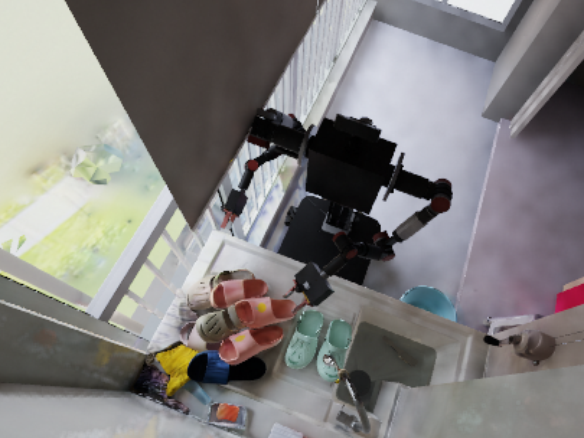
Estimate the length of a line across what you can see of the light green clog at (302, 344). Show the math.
True size ~ 23.6 cm
Endpoints: (294, 368), (315, 311)
Size in the image = sqrt((315 - 294)**2 + (368 - 311)**2) = 61 px
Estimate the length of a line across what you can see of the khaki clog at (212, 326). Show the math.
True size ~ 14.4 cm
Endpoints: (198, 334), (237, 315)
Size in the image = sqrt((237 - 198)**2 + (334 - 315)**2) = 43 px
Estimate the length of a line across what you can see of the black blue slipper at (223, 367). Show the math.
True size ~ 27.8 cm
Endpoints: (187, 367), (266, 367)
Size in the image = 266 - 187 = 79 px
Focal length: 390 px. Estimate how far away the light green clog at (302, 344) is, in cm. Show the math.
Depth = focal length * true size / size in the image = 390 * 23.6 / 61 = 150.9 cm
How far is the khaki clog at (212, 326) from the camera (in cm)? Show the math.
Depth = focal length * true size / size in the image = 390 * 14.4 / 43 = 130.6 cm
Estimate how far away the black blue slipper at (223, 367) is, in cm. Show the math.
Depth = focal length * true size / size in the image = 390 * 27.8 / 79 = 137.2 cm
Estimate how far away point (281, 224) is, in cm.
277.2
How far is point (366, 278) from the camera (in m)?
2.684
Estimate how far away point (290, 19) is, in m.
1.550
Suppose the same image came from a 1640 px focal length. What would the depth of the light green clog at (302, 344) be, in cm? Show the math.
Depth = focal length * true size / size in the image = 1640 * 23.6 / 61 = 634.5 cm
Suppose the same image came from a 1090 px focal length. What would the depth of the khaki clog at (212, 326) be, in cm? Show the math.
Depth = focal length * true size / size in the image = 1090 * 14.4 / 43 = 365.0 cm
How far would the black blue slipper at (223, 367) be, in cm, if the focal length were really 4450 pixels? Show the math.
Depth = focal length * true size / size in the image = 4450 * 27.8 / 79 = 1565.9 cm
